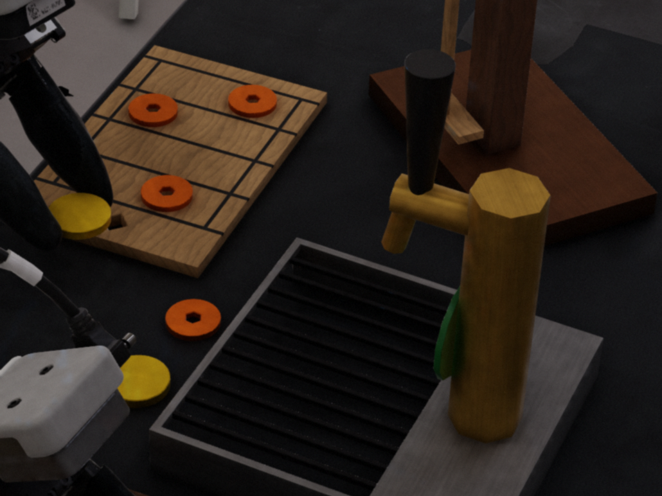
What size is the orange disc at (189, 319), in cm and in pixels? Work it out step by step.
Physical span ≈ 2.6 cm
Edge pixels: (165, 319), (220, 319)
Span in the image = 220 − 165 = 55 px
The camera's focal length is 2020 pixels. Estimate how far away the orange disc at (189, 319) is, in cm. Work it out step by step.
Distance = focal length × physical span / span in the image = 2020 × 2.6 / 55 = 95.5 cm
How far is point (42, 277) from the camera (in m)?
0.754
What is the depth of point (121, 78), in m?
1.104
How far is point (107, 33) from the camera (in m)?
2.469
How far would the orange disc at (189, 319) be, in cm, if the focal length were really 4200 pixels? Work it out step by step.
Distance = focal length × physical span / span in the image = 4200 × 2.6 / 55 = 198.5 cm
